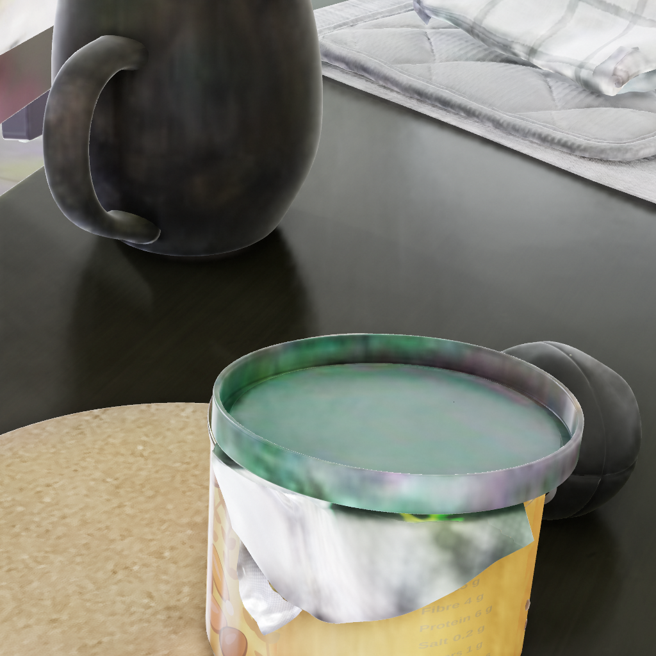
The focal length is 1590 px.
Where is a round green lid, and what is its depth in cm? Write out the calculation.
Location: (462, 433)
Edges: (212, 410), (582, 436)
Apparent size = √((582 − 212)² + (436 − 410)²) = 371 px
Real size ≈ 8.9 cm
Depth = focal length × real size ÷ apparent size = 1590 × 8.9 ÷ 371 = 38.1 cm
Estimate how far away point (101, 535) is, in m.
0.45
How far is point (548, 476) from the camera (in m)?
0.35
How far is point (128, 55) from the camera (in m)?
0.55
